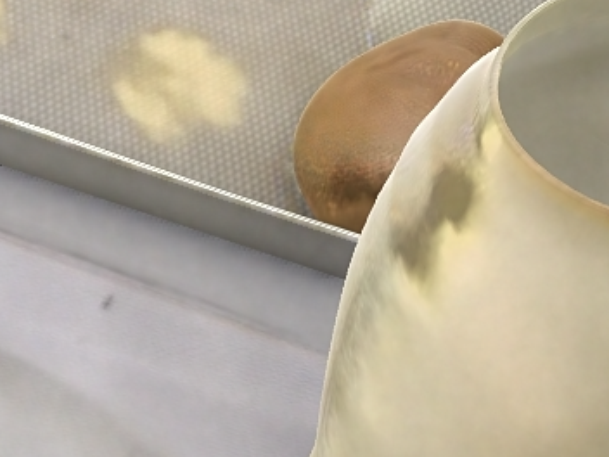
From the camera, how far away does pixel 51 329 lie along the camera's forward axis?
106.0cm

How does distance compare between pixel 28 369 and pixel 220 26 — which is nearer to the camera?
pixel 28 369

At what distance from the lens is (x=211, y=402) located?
41.18 inches

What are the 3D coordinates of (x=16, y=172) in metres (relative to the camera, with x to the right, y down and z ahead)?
(-0.118, -0.023, 1.109)

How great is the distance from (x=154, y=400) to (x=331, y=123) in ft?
0.448

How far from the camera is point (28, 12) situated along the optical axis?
3.822 feet

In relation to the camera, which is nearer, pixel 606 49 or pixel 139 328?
pixel 606 49

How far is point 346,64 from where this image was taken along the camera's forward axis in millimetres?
1116

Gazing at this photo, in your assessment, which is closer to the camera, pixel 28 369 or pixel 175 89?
pixel 28 369

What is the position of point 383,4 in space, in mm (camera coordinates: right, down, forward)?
(35, -99, 1192)

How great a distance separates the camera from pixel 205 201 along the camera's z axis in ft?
3.533

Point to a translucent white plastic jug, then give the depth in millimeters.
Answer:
(528,243), 761 millimeters

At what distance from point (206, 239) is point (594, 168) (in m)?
0.241

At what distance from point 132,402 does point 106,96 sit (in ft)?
0.517

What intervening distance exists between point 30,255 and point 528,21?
0.349 m

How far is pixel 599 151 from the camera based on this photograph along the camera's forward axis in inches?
35.13

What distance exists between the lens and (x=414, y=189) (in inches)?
31.54

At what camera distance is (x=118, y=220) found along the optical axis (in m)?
1.099
